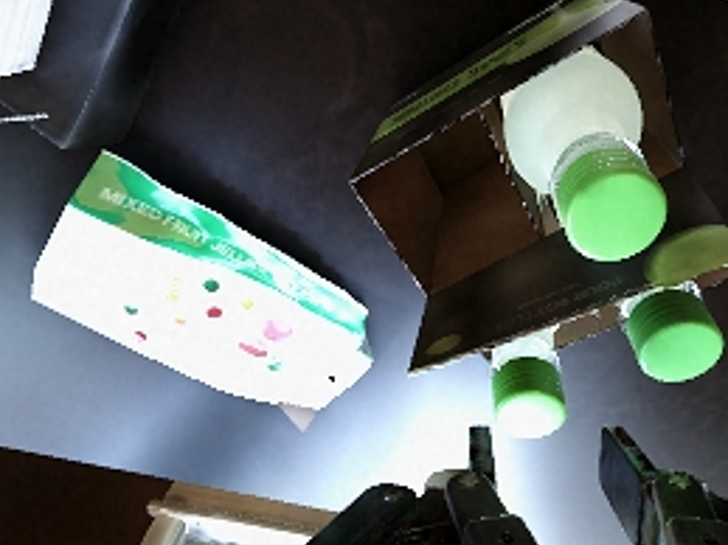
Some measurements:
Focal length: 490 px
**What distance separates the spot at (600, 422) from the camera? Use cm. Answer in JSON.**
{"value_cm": 37.5}

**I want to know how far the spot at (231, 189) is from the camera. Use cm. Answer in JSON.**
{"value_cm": 32.7}

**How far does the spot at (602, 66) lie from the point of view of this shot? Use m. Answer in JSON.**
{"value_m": 0.153}

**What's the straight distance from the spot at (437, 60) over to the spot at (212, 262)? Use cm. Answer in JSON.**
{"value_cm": 18.7}

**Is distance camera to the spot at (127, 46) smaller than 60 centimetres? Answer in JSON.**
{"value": true}

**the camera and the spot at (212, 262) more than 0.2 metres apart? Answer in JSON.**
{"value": true}

